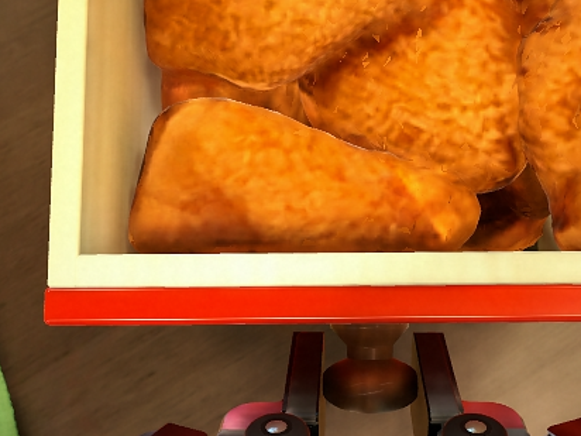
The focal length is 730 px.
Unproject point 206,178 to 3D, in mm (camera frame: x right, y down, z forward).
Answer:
(-17, -8, 153)

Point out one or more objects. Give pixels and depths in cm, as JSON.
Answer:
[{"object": "drawer", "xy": [85, 122], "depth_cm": 13.6}]

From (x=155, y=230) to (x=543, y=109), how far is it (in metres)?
0.084

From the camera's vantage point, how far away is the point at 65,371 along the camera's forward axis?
234mm

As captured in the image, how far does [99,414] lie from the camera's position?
23.2 centimetres

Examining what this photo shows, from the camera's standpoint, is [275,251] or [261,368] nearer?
[275,251]

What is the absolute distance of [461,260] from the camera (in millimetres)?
127

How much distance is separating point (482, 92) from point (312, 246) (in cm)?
4.9

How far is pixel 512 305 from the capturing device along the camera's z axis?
0.412ft

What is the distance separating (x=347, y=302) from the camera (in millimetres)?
128

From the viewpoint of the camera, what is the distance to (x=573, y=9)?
0.478 ft

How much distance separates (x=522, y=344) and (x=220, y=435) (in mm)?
118

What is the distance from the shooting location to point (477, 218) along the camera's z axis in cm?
15.9

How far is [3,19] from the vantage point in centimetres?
24.3

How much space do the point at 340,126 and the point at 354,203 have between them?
0.89 inches

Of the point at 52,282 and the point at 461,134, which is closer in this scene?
the point at 52,282

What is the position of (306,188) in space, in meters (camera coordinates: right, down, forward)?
(0.004, -0.006, 0.153)

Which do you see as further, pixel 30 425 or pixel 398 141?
pixel 30 425
